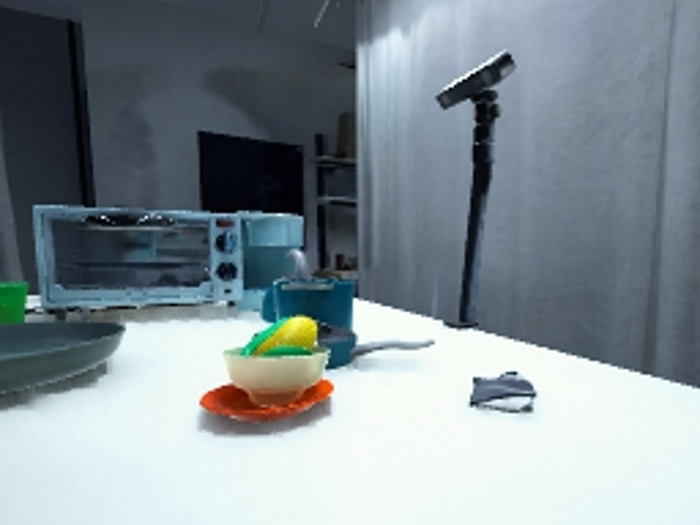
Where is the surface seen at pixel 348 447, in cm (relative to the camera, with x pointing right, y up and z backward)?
(0.5, -11.6, -25.3)

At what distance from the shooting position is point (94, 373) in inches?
18.62

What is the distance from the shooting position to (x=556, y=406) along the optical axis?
291mm

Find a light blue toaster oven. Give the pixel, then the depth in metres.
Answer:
[236,263], 0.905 metres

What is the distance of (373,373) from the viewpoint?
1.363 feet

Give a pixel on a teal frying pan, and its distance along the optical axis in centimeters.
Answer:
(345,351), 44.4 centimeters

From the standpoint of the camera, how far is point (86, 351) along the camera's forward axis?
43.3 cm

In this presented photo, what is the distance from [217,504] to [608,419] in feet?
0.83

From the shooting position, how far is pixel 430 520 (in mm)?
171

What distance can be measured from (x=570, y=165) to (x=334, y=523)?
1106mm

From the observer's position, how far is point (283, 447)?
0.26 metres

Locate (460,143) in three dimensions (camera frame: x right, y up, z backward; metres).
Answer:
(0.452, 0.433, -1.541)

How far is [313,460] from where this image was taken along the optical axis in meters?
0.24

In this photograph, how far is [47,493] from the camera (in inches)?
9.14

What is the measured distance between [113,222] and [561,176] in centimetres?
100.8

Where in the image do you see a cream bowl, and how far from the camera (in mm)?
(266, 384), 312 mm
